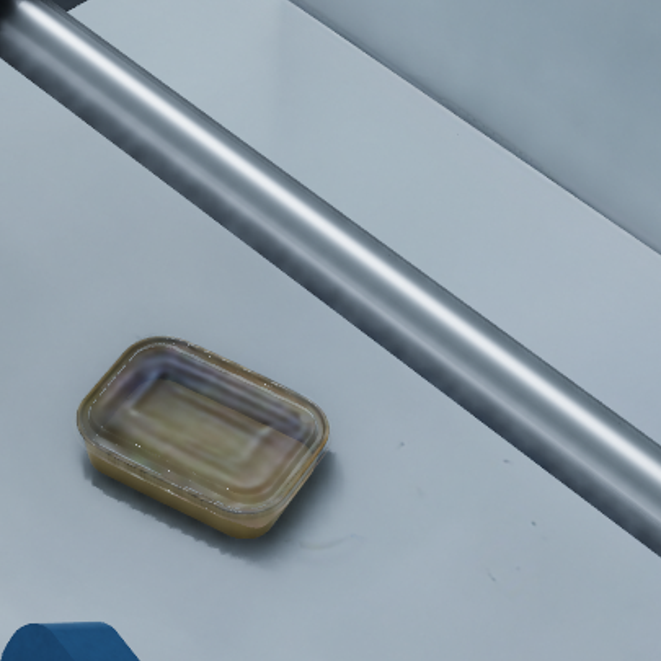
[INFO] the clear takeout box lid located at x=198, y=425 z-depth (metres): 1.67
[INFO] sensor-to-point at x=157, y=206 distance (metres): 1.88
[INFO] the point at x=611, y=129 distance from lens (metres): 1.85
